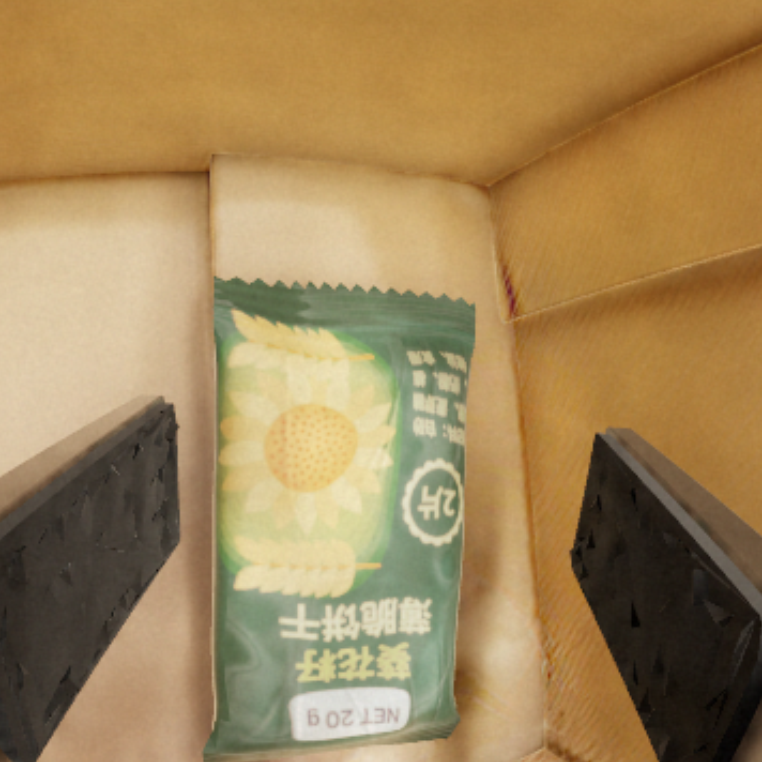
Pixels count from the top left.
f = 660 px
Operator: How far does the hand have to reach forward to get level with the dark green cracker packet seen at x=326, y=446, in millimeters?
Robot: Around 17 mm forward.
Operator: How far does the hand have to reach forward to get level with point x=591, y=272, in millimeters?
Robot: Around 32 mm forward.
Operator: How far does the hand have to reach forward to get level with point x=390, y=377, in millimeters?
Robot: Around 26 mm forward.
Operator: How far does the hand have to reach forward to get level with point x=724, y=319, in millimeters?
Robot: Around 8 mm forward.
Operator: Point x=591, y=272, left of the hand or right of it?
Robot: Right!
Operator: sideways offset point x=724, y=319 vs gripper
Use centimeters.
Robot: For point x=724, y=319: 5.5 cm right.
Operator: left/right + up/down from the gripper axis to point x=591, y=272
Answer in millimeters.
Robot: It's 39 mm right and 30 mm up.
